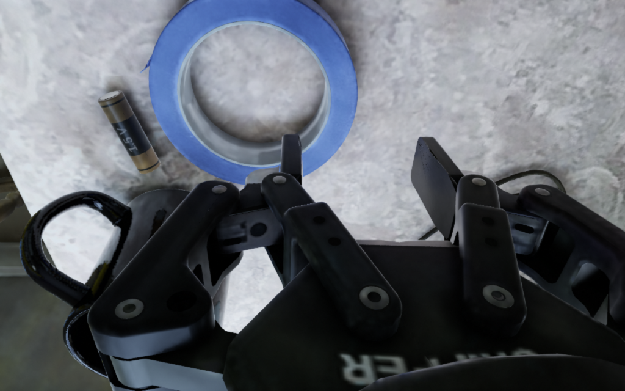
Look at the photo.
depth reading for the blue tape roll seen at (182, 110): 21cm.
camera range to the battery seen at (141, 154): 24cm.
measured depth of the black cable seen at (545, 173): 27cm.
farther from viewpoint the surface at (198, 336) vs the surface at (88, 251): The surface at (88, 251).
